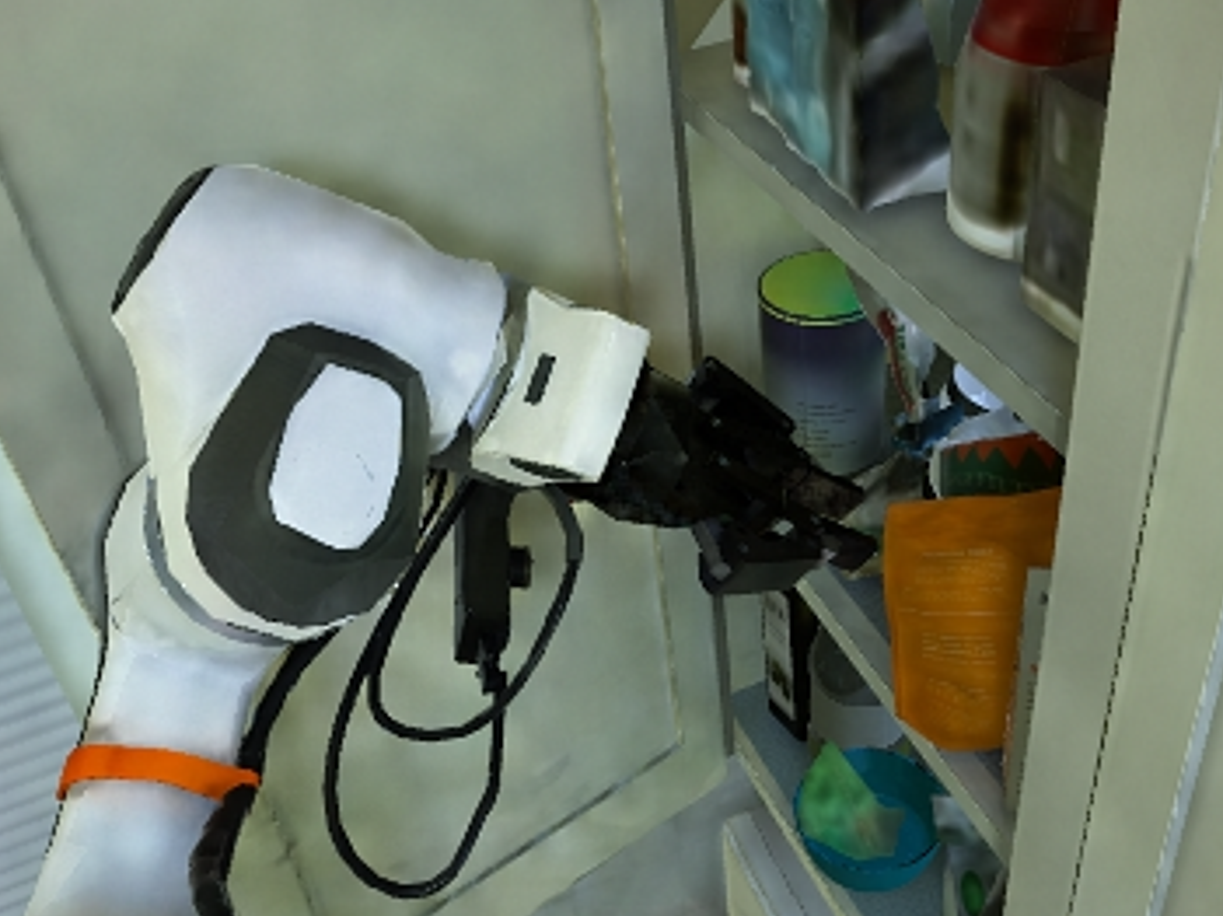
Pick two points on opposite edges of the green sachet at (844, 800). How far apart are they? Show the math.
Real size ≈ 8.6 cm
Endpoints: (804, 780), (899, 828)
Apparent size = √((899 − 804)² + (828 − 780)²) = 106 px
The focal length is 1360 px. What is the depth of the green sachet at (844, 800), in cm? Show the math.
Depth = focal length × real size ÷ apparent size = 1360 × 8.6 ÷ 106 = 110.3 cm
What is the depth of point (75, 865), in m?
0.512
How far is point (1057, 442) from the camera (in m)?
0.544
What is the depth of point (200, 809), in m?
0.549
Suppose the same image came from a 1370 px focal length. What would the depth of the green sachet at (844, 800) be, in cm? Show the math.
Depth = focal length × real size ÷ apparent size = 1370 × 8.6 ÷ 106 = 111.2 cm
